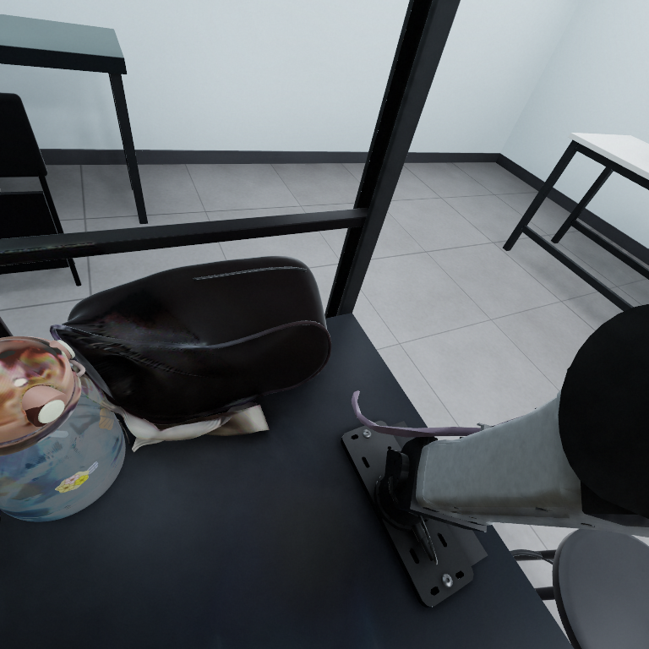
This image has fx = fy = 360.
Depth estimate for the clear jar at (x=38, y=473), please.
Depth: 29.5 cm.
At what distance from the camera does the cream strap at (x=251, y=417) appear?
Close to 45.8 cm.
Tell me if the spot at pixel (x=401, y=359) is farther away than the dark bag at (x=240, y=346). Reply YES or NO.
YES
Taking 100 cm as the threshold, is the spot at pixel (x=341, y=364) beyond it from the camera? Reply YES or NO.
NO
